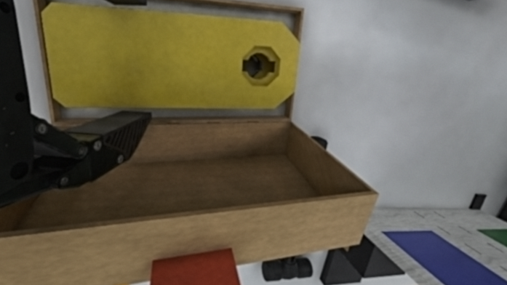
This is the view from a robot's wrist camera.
### Which way, and how far, should the hand shift sideways to be centered on the black hammer?
Right by 13.4 centimeters

### Which way, and how far, should the hand shift sideways to be centered on pixel column 409, row 150?
Right by 33.0 centimeters

### Which way, and how far, should the hand shift sideways to be centered on pixel column 192, row 119?
Right by 3.5 centimeters

### remaining end effector advance to the black hammer?
Around 5.8 centimeters

### Say whether I should move up or down, in my camera's view, to point at the black hammer.
Down

### How far ahead of the fingertips, along the approach axis, is pixel column 192, row 119?
Around 2.6 centimeters

### up or down in the cam view to aim at pixel column 192, row 119
Down

### What's the remaining forward stroke to pixel column 409, row 150?
Around 14.2 centimeters

